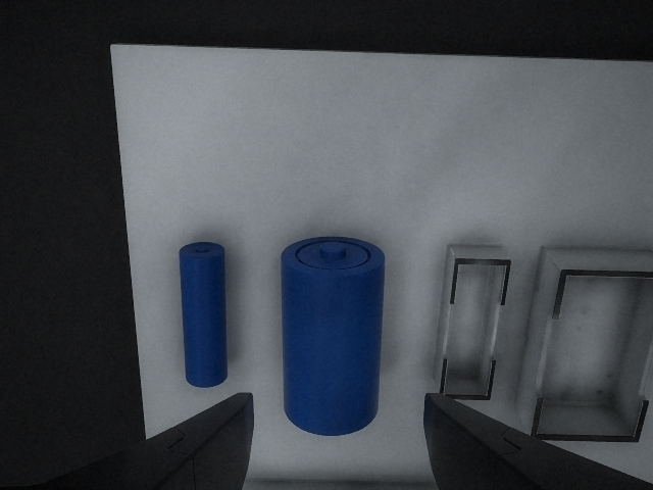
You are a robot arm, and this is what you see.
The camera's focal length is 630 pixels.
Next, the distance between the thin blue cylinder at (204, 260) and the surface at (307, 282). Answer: 1.5 inches.
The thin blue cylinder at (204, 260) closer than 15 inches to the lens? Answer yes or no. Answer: Yes.
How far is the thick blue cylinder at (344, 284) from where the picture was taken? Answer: 7.3 inches.
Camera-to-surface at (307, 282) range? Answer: 7.3 inches.
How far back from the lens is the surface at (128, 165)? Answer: 8.1 inches.
